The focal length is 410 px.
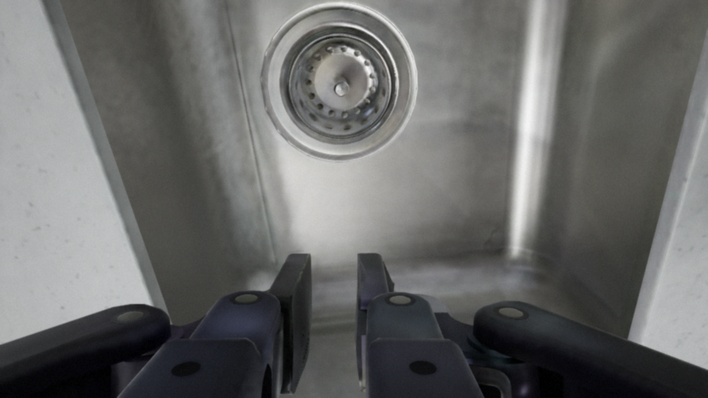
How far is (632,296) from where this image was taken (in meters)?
0.26

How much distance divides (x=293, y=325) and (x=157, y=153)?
7.91 inches

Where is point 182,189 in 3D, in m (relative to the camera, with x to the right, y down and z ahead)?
(-0.116, -0.006, 0.279)

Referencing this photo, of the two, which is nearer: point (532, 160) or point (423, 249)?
point (532, 160)

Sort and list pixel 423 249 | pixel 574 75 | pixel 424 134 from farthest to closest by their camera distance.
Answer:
pixel 423 249
pixel 424 134
pixel 574 75

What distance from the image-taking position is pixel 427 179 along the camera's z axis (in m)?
0.35

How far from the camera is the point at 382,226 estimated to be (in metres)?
0.37

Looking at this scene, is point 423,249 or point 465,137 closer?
point 465,137

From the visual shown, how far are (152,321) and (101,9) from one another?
0.652 ft

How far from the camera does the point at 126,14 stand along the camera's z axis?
0.743 feet

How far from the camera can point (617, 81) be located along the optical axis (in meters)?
0.25

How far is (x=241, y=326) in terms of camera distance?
0.213 ft

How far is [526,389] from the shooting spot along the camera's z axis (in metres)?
0.07

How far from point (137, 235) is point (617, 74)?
287 millimetres

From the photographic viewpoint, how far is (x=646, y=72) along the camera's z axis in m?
0.23

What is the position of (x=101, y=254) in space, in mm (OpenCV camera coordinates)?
(-123, 27, 201)

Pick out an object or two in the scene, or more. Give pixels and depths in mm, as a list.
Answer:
- sink drain strainer [339, 86]: 326 mm

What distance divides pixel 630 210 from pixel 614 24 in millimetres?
113
